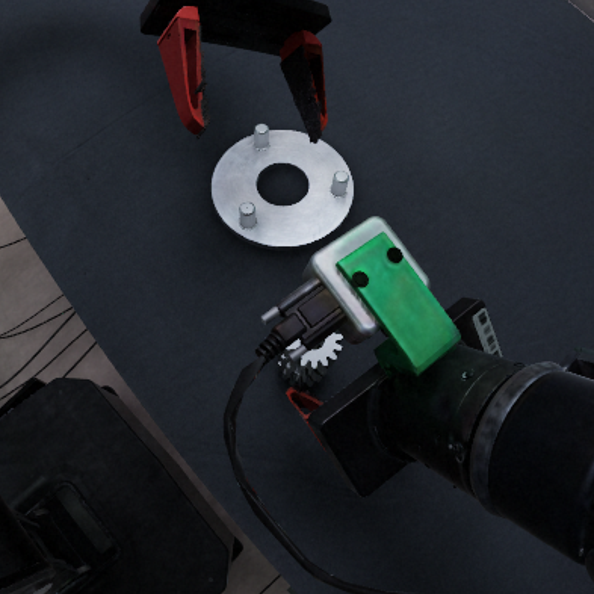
est. distance the surface at (55, 522) to the silver carrier disc at (257, 221) (mm) ... 827
the surface at (505, 105) camera range (mm) ... 551
the silver carrier disc at (257, 221) distance from viewpoint (mm) ... 458
